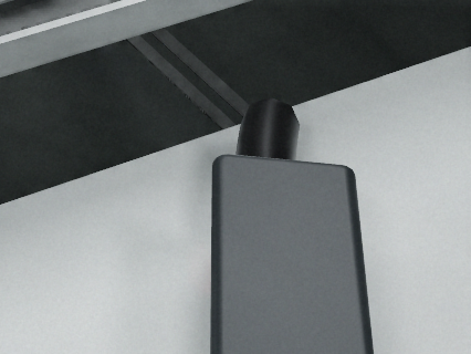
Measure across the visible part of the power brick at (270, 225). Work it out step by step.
Real size ≈ 3.9 cm
Edge pixels: (211, 225), (360, 225)
Size in pixels = 360 − 211 = 149 px
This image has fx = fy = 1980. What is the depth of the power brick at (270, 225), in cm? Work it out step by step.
Depth = focal length × real size ÷ size in pixels = 1980 × 3.9 ÷ 149 = 51.8 cm
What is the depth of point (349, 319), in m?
0.493
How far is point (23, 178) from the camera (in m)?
1.626
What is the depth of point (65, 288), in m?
0.558
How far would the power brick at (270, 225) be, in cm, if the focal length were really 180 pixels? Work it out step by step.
Depth = focal length × real size ÷ size in pixels = 180 × 3.9 ÷ 149 = 4.7 cm
